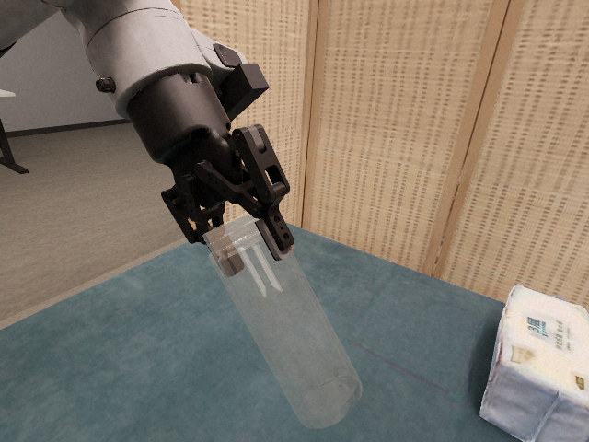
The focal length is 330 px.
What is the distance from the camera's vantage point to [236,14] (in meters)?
0.765

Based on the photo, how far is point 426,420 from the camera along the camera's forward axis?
427 millimetres

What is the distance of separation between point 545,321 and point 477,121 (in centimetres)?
56.6

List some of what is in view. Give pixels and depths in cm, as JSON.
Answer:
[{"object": "clear cylindrical container", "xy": [312, 364], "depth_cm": 27.2}]

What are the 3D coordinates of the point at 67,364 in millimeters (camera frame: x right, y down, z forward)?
(-325, 205, 475)

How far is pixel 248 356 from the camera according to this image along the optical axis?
0.502 metres

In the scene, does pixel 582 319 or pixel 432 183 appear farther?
pixel 432 183

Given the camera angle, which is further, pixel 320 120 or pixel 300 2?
pixel 320 120

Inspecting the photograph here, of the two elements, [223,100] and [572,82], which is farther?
[572,82]

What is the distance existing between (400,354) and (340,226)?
2.278 feet

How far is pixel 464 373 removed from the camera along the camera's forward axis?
495 mm

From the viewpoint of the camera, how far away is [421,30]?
853mm

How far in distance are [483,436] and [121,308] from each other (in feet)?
1.885

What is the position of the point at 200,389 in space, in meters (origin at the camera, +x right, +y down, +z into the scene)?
(-0.128, 0.228, 0.450)

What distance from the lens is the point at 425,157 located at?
0.954 m

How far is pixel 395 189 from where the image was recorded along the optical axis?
1.036m

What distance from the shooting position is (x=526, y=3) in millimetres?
726

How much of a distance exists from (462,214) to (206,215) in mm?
856
